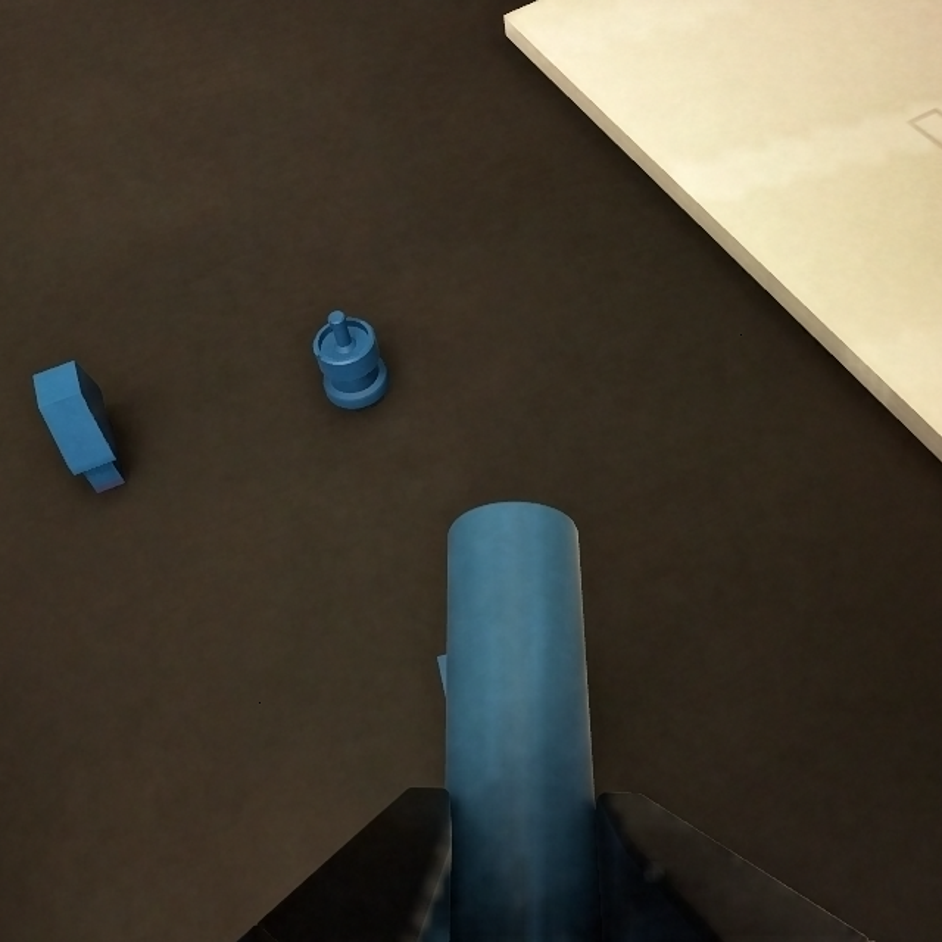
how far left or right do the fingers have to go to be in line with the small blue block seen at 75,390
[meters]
For the small blue block seen at 75,390: 0.081 meters left.
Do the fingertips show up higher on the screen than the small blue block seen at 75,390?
No.
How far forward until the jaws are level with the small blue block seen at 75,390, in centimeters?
12.8 centimeters in the pointing direction.
